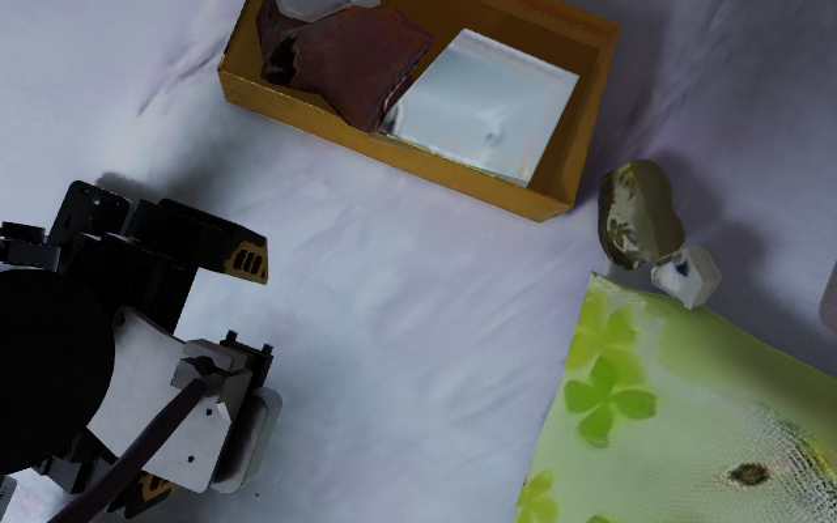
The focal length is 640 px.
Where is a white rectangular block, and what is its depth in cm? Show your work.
Position in the image: (485, 110)
Endpoints: (418, 78), (551, 133)
Apparent size = √((551 − 418)² + (133 − 78)²) = 144 px
Real size ≈ 14.0 cm
Distance = focal length × real size / apparent size = 640 × 14.0 / 144 = 62.2 cm
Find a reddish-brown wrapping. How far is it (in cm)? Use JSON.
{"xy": [368, 79], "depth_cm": 62.0}
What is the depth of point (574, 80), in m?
0.623
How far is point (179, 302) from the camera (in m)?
0.292
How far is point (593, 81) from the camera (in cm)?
65.1
